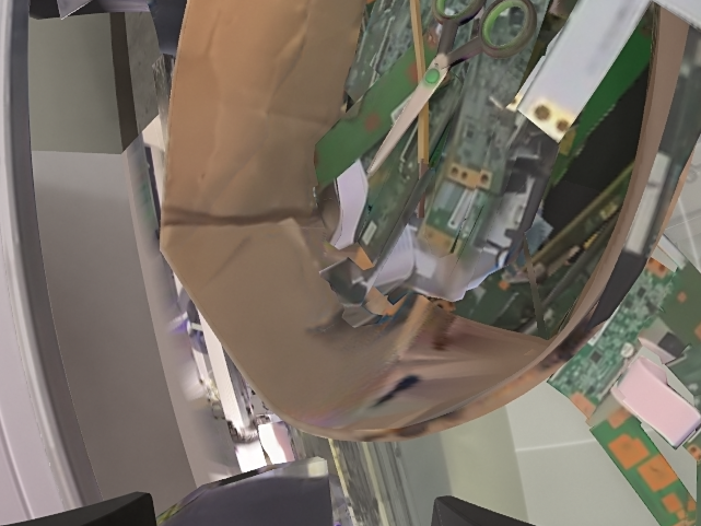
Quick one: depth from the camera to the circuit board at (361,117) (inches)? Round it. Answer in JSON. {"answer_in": 12}
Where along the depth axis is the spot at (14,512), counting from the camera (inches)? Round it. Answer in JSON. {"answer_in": 8}
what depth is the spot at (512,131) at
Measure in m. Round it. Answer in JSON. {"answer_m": 0.25}
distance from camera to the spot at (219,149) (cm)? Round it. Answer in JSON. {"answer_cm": 30}
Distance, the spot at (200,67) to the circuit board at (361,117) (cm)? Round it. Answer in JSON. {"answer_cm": 11}
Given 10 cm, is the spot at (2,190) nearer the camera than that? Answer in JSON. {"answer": false}
